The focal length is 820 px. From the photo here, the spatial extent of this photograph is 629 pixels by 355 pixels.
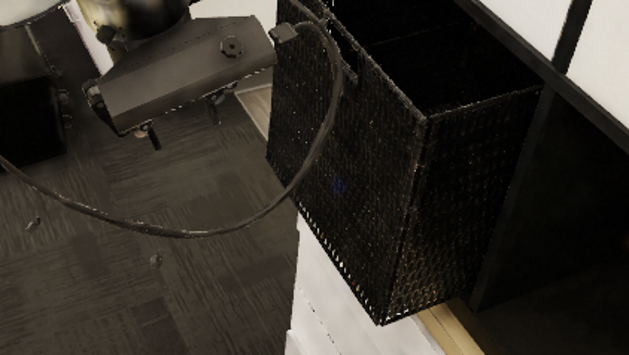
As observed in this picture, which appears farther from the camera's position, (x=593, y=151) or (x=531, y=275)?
(x=531, y=275)

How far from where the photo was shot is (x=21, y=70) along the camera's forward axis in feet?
7.35

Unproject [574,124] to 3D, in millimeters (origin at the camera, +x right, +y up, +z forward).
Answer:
(253, 51, 810)

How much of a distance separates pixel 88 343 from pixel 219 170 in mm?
691

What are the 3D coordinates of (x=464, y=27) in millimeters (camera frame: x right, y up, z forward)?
(211, 211, 1172)

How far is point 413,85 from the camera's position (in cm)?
120.0

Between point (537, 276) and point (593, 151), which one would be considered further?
point (537, 276)

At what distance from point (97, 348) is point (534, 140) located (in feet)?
4.71

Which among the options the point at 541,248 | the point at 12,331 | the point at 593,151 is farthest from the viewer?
the point at 12,331

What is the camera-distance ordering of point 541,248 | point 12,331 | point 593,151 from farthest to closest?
1. point 12,331
2. point 541,248
3. point 593,151

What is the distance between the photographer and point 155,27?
2.025ft

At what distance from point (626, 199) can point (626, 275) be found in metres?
0.13

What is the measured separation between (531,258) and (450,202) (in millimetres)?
167

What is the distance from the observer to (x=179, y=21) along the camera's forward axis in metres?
0.63

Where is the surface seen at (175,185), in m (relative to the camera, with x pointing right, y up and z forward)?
(-0.405, -0.024, 2.380)

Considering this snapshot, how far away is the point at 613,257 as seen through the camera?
106.9 cm

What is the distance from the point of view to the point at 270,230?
228.4cm

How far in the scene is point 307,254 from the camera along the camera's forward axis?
4.520 feet

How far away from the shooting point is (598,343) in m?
0.97

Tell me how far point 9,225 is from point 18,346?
1.333ft

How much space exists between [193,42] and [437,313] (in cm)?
55.6

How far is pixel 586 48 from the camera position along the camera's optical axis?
71.2 cm
